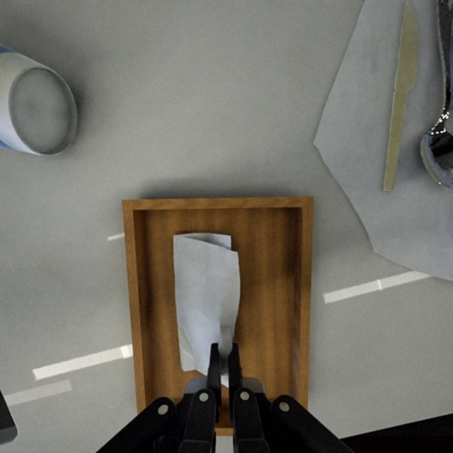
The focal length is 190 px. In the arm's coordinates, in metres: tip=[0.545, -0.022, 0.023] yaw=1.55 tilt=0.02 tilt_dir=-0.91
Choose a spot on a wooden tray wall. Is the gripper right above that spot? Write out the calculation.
Wooden tray wall: pixel (304, 277)
Where the gripper would land: (226, 324)
Error right in the image ~ 0.063 m
Error up in the image ~ 0.052 m
Image right, in the arm's axes = (cos(yaw), sin(yaw)) = (cos(1.55), sin(1.55)) = (0.021, 1.000)
Image up, in the arm's axes = (-sin(yaw), cos(yaw)) = (-1.000, 0.021)
Move = error right * image right + error up * image up = 0.063 * (0.021, 1.000) + 0.052 * (-1.000, 0.021) = (-0.051, 0.064) m
Target = tip + move = (0.545, -0.022) + (-0.051, 0.064) = (0.494, 0.042) m
Length of the move = sqrt((-0.051)**2 + 0.064**2) = 0.082 m
Lined up (within 0.02 m)? 0.082 >= 0.02, so no
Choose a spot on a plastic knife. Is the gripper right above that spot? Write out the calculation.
Plastic knife: pixel (397, 111)
Where the gripper would land: (226, 324)
Error right in the image ~ 0.143 m
Error up in the image ~ 0.189 m
Image right, in the arm's axes = (cos(yaw), sin(yaw)) = (cos(1.55), sin(1.55)) = (0.021, 1.000)
Image up, in the arm's axes = (-sin(yaw), cos(yaw)) = (-1.000, 0.021)
Move = error right * image right + error up * image up = 0.143 * (0.021, 1.000) + 0.189 * (-1.000, 0.021) = (-0.186, 0.147) m
Target = tip + move = (0.545, -0.022) + (-0.186, 0.147) = (0.359, 0.125) m
Length of the move = sqrt((-0.186)**2 + 0.147**2) = 0.237 m
Lined up (within 0.02 m)? 0.237 >= 0.02, so no
